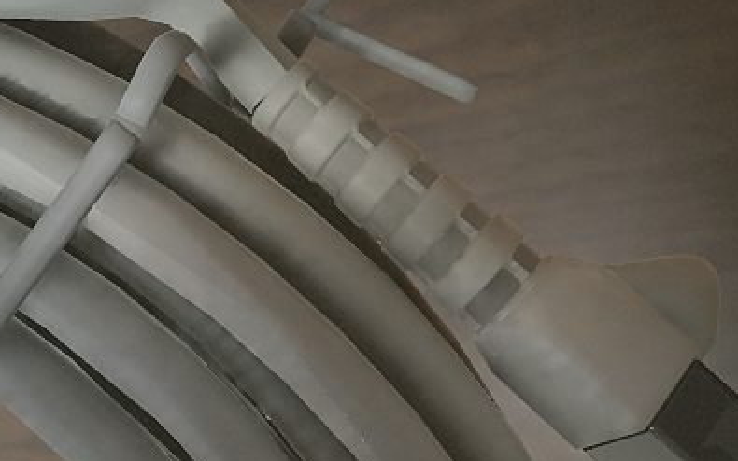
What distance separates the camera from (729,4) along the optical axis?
0.139 m

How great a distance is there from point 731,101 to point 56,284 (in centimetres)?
10.5

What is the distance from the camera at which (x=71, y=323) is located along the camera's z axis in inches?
2.52

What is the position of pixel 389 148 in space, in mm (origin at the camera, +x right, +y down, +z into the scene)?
(1, -5, 67)

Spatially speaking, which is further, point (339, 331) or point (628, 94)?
point (628, 94)

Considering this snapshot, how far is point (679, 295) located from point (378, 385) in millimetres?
21

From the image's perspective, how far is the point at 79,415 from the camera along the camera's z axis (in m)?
0.065

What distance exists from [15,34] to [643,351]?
0.044 metres

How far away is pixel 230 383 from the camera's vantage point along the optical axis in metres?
0.074

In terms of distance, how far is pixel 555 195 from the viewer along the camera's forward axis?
153 millimetres

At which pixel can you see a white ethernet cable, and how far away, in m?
(14, 135), 0.062 m

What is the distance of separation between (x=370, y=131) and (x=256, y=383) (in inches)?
0.72

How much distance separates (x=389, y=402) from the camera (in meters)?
0.064

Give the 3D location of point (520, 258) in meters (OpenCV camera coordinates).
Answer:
(0.010, 0.002, 0.067)

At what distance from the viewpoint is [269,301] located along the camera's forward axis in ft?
0.206

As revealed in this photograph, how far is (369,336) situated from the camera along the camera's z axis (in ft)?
0.218
